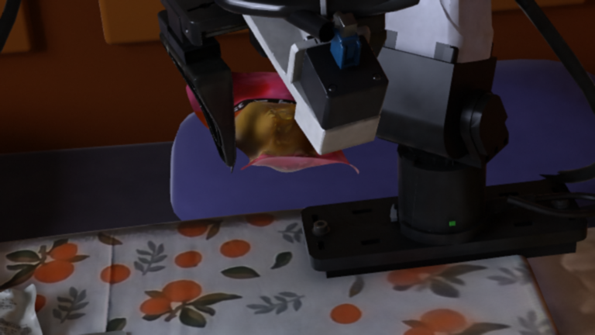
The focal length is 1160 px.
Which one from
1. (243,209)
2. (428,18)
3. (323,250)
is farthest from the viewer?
(243,209)

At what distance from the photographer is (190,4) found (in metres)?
0.57

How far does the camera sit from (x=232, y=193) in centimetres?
128.4

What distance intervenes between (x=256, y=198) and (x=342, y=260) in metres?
0.48

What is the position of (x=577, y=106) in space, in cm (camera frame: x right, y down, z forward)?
(32.5, -7.1, 134.4)

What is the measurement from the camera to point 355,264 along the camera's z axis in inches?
31.85

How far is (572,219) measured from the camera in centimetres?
83.5

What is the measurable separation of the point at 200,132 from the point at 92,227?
0.17 metres

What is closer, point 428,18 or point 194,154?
point 428,18

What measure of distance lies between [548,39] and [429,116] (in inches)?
4.25

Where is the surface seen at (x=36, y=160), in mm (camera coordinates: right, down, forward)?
(-348, -10, 1547)

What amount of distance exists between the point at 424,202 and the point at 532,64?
702mm

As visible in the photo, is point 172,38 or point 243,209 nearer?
point 172,38

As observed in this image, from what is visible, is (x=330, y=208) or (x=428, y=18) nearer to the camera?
(x=428, y=18)

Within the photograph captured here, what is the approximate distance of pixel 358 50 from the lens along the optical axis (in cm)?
50.2

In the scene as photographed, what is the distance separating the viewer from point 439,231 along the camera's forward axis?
31.83 inches

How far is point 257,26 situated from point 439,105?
0.712ft

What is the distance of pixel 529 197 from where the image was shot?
2.722 feet

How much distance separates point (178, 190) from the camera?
4.352 feet

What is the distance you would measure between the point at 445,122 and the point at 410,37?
0.06 metres

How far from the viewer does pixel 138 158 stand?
154.0 centimetres

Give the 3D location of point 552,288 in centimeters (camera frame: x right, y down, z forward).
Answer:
(27.1, 12.8, 123.3)

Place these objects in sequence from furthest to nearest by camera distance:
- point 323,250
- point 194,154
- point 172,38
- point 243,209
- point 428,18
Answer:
point 194,154 > point 243,209 > point 323,250 > point 428,18 > point 172,38
